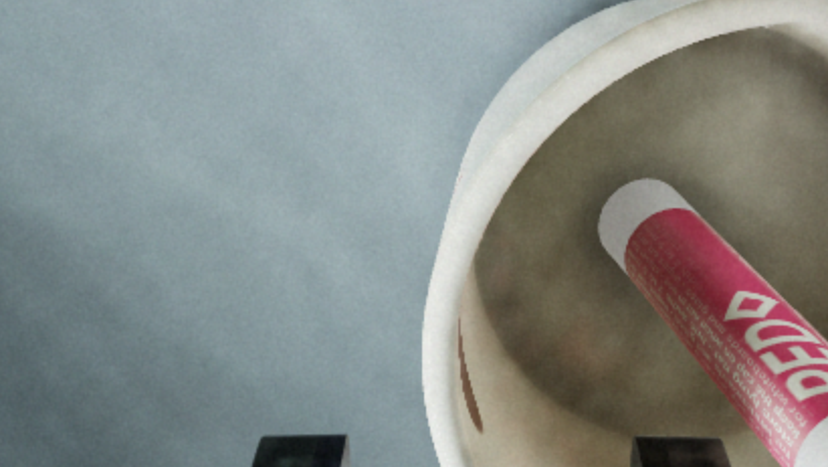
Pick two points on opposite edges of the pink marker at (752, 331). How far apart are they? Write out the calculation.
Physical size ≈ 1.7 cm
Edges: (705, 371), (787, 302)
Apparent size = √((787 − 705)² + (371 − 302)²) = 107 px
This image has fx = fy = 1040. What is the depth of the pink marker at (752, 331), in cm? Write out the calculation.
Distance from the camera = focal length × physical size ÷ apparent size = 1040 × 1.7 ÷ 107 = 16.5 cm
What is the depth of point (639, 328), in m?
0.228
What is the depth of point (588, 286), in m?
0.226
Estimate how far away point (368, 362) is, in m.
0.236
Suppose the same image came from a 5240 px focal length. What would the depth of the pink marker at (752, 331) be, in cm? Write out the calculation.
Distance from the camera = focal length × physical size ÷ apparent size = 5240 × 1.7 ÷ 107 = 83.3 cm
